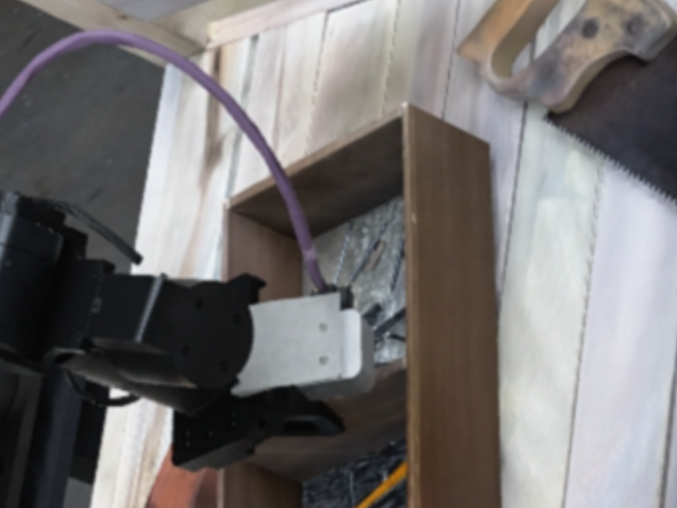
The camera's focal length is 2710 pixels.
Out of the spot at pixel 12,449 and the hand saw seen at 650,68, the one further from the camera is the spot at pixel 12,449.
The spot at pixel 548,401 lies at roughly 5.1ft from the camera.
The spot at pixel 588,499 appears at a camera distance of 4.9ft.
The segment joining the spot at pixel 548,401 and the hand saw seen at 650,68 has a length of 0.7ft.
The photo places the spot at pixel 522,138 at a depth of 5.4ft.
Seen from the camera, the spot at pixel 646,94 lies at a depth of 5.1ft.
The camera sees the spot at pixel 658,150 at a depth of 5.0ft.
